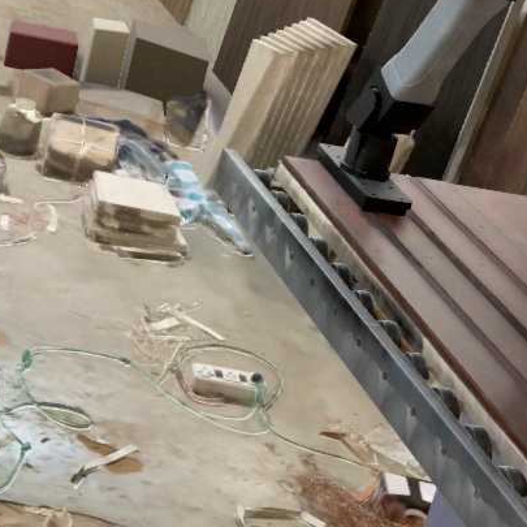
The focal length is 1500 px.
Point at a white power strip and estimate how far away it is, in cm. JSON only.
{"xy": [195, 372], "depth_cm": 347.4}
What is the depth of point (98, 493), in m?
2.923
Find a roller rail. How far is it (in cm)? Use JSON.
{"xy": [315, 280], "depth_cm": 175.1}
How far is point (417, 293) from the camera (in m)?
1.700
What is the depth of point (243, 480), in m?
3.154
